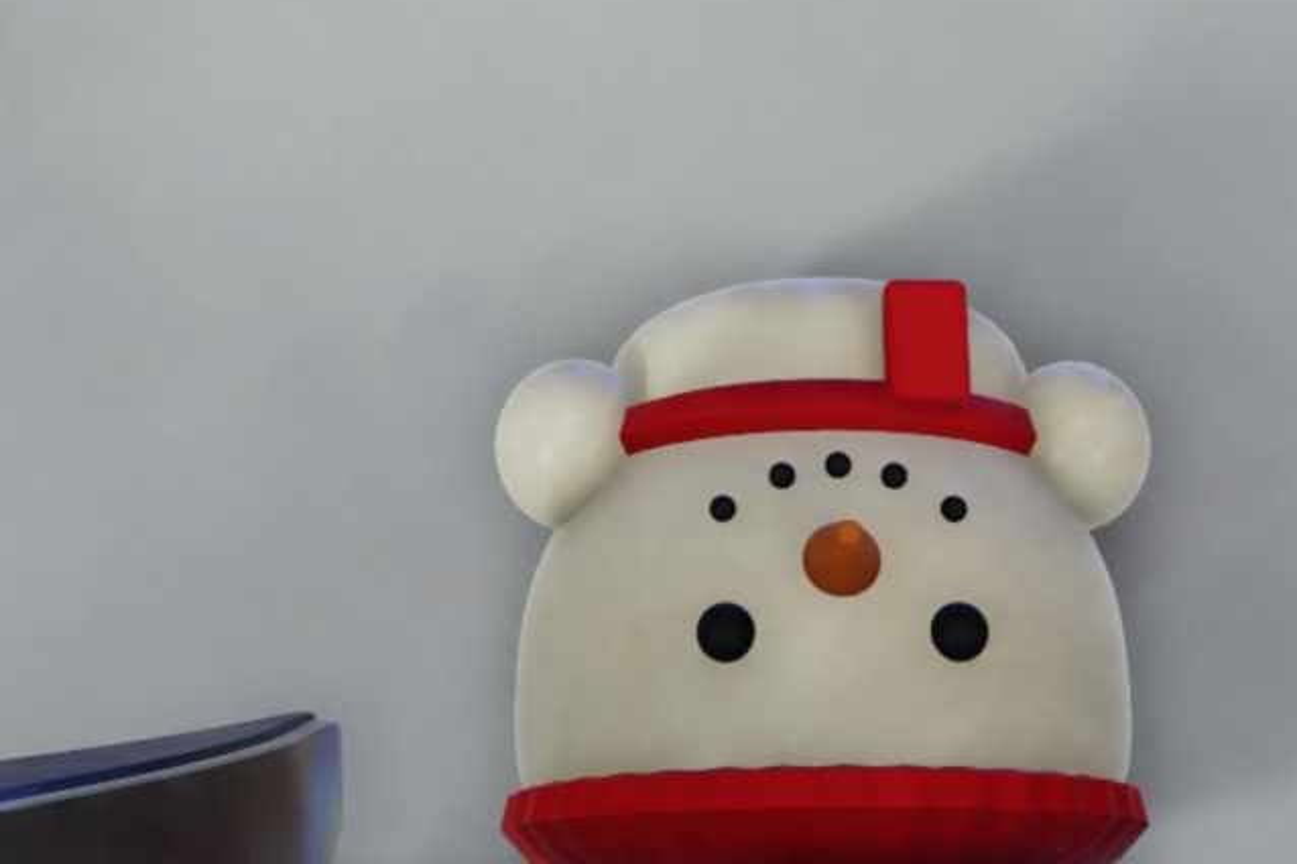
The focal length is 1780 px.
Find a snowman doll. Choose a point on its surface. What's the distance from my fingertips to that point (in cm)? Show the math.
Where the fingertips would meet: pixel (861, 782), depth: about 13.5 cm
Snowman doll: pixel (732, 549), depth: about 12.8 cm
Forward = object depth - fingertip depth = 12.8 - 13.5 = -0.7 cm
Right of the fingertips: about -1.0 cm
Down from the fingertips: about -1.9 cm
Straight-line distance = sqrt(forward^2 + right^2 + down^2) = sqrt((-0.7)^2 + (-1.0)^2 + (-1.9)^2) = 2.3 cm
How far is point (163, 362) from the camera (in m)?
0.173
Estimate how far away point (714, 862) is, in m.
0.125
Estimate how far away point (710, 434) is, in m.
0.136
